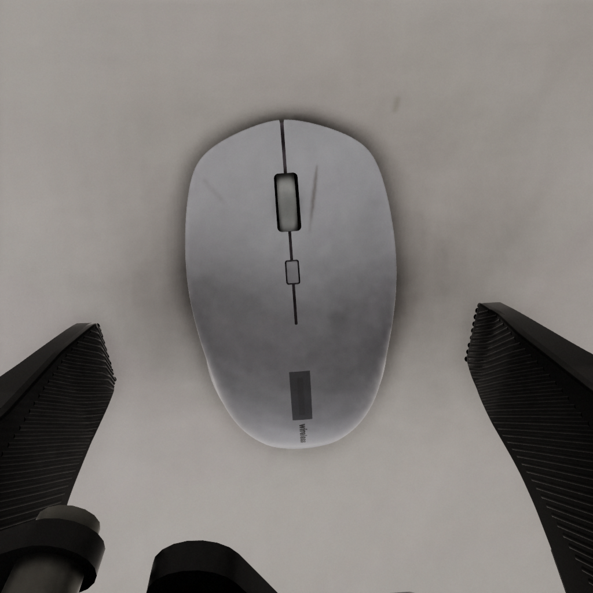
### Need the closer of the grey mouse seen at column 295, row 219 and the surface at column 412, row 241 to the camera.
The grey mouse seen at column 295, row 219

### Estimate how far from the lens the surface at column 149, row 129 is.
5 in

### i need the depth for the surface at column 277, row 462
7 in

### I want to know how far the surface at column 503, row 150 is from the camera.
6 in

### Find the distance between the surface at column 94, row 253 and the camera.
6 in

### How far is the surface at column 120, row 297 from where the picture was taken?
6 in

